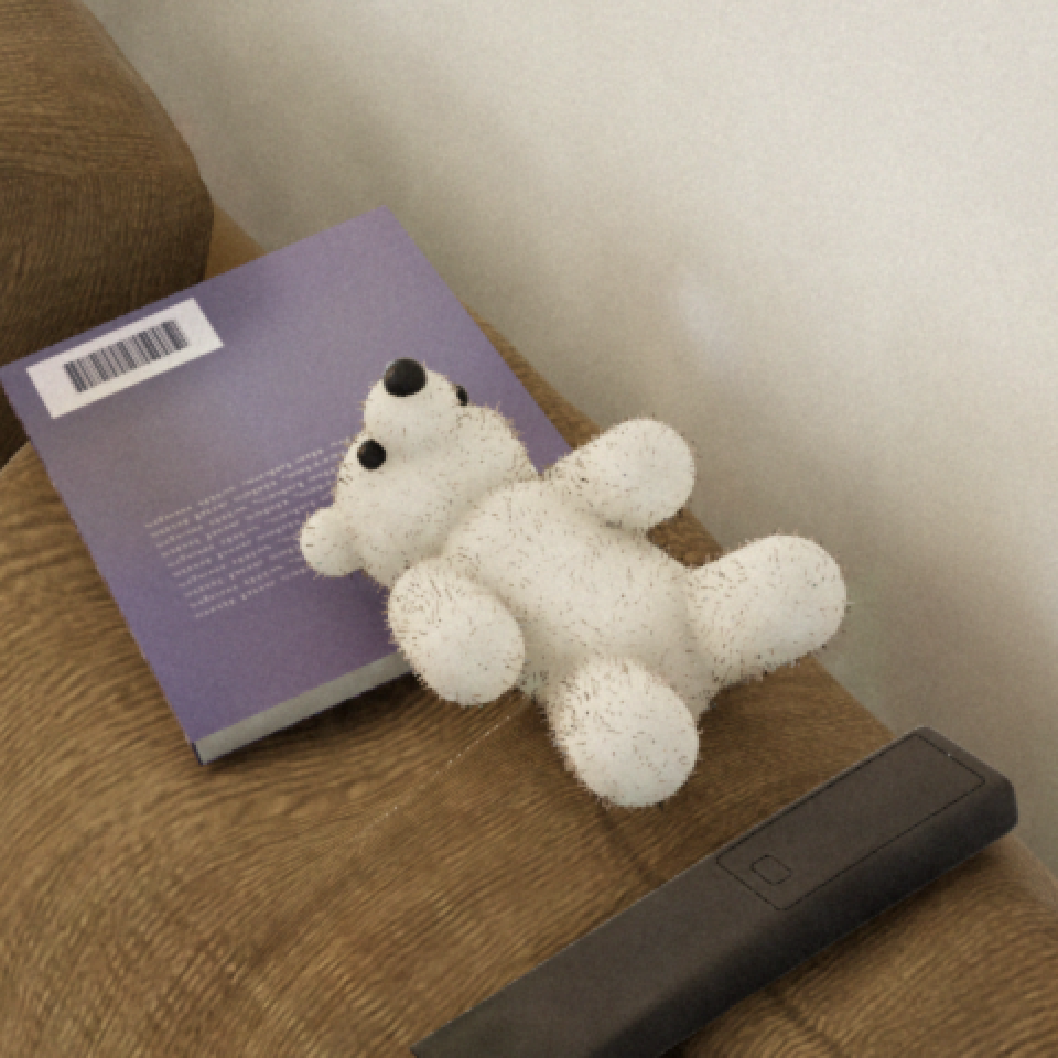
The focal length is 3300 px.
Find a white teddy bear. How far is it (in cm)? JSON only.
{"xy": [583, 640], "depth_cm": 97.3}
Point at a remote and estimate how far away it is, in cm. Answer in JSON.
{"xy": [847, 818], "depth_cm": 92.6}
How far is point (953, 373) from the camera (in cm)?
112.2
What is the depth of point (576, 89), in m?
1.280
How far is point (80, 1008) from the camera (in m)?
1.024
